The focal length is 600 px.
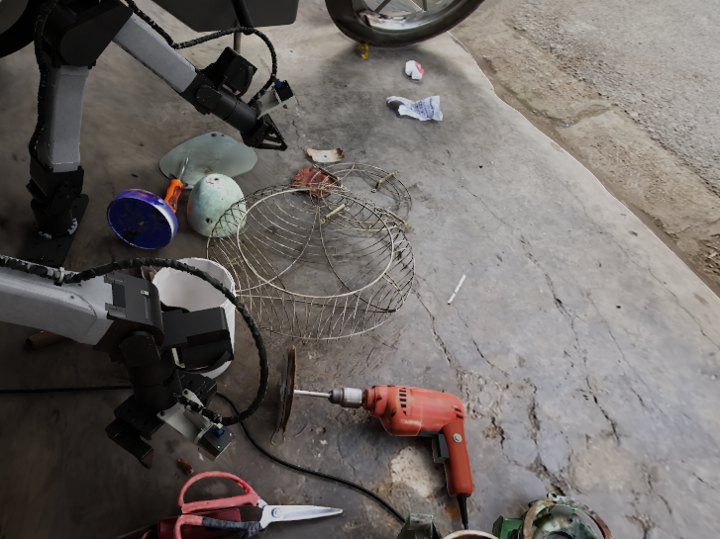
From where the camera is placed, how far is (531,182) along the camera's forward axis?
5.007 ft

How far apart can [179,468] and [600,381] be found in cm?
75.5

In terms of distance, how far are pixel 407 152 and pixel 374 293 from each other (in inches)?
19.71

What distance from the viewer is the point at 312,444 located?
93.2 centimetres

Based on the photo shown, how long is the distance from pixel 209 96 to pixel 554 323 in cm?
80.3

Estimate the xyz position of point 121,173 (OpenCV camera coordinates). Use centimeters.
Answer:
(-50.8, -20.5, 129.1)

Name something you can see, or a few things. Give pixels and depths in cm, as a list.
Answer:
- red handled scissors (304, 511): 84.4 cm
- red power drill (433, 422): 93.8 cm

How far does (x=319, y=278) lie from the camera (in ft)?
3.86

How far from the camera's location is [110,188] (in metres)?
1.25

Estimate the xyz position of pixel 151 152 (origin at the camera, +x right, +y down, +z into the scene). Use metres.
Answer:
(-0.468, -0.261, 1.355)

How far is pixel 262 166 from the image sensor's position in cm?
138.9

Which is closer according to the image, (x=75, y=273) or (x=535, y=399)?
(x=75, y=273)

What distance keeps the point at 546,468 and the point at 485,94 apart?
3.986 feet

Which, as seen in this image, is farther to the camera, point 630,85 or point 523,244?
point 630,85

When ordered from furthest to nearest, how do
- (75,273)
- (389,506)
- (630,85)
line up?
(630,85)
(389,506)
(75,273)

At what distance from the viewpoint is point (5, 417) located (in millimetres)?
882

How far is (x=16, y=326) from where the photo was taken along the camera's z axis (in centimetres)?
99.0

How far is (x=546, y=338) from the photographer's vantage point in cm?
116.7
